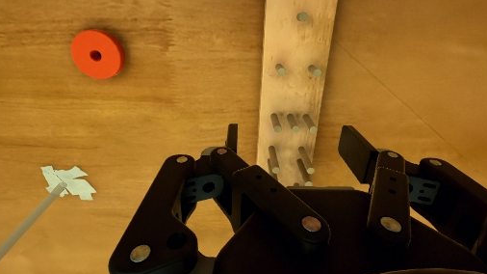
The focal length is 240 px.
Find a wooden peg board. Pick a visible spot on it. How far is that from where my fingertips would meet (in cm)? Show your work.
Where the fingertips would meet: pixel (287, 131), depth ≈ 17.4 cm
Wooden peg board: pixel (286, 31), depth ≈ 18.0 cm
Ahead = object depth − fingertip depth = 18.0 − 17.4 = 0.6 cm
Right of the fingertips ≈ 0.0 cm
Down from the fingertips ≈ -7.5 cm
Total distance = √(ahead² + right² + down²) = √(0.6² + 0.0² + (-7.5)²) = 7.5 cm
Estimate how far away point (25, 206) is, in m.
0.25
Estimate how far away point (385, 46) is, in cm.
19.9
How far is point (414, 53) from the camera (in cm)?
20.1
